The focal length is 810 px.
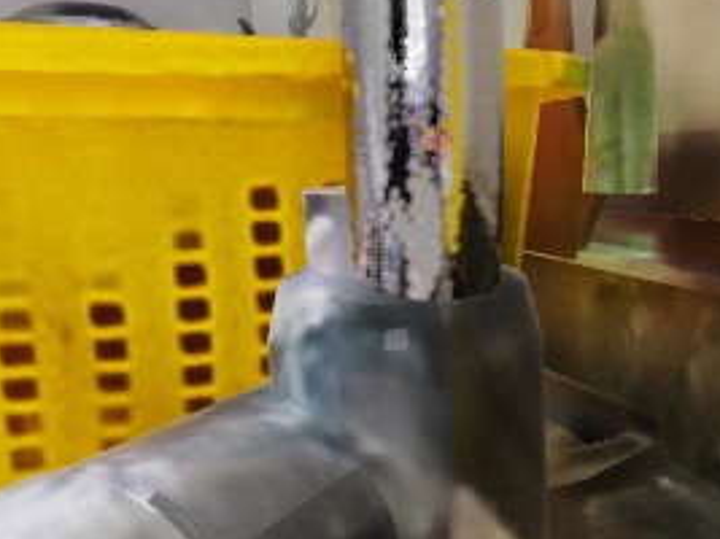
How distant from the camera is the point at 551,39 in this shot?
31.0 cm

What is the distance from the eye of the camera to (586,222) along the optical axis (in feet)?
0.95

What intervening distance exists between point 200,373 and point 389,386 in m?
0.10

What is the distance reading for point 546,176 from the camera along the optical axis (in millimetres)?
321

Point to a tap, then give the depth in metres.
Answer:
(389, 505), 0.103 metres

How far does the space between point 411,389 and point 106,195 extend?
105mm

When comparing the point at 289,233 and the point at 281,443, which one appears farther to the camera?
the point at 289,233

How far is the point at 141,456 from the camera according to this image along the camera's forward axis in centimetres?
9.3

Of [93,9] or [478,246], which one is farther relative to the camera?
[93,9]

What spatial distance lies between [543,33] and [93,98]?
197 mm

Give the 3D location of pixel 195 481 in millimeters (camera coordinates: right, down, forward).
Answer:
(-17, 22, 89)

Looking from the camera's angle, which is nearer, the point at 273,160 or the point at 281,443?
the point at 281,443

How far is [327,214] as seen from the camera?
109 millimetres

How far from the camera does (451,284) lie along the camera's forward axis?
0.333 ft

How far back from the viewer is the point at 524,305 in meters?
0.11

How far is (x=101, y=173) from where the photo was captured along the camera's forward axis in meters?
0.18

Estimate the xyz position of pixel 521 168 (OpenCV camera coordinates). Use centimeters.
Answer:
(4.3, -2.6, 20.8)

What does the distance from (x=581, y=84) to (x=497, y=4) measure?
0.347ft
